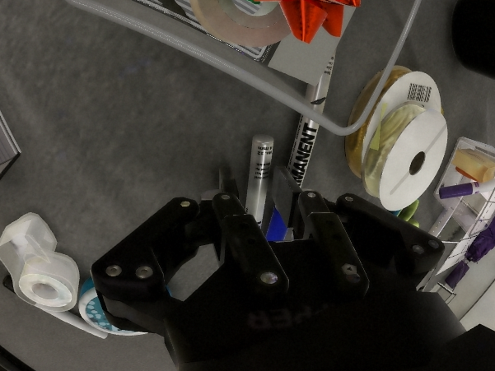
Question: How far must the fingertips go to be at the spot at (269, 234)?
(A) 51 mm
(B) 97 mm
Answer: (A) 51 mm

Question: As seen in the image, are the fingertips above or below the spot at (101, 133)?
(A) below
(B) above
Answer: (A) below

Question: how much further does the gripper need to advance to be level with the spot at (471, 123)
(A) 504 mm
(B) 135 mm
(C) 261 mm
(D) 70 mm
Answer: (D) 70 mm

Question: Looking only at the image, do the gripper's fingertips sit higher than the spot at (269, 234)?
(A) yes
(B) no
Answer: (A) yes

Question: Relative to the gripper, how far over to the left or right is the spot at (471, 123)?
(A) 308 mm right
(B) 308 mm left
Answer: (A) 308 mm right

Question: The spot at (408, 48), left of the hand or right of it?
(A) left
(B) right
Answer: (B) right

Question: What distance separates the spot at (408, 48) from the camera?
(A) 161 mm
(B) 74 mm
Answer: (A) 161 mm

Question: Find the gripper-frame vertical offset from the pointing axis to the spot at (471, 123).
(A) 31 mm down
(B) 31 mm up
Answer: (B) 31 mm up

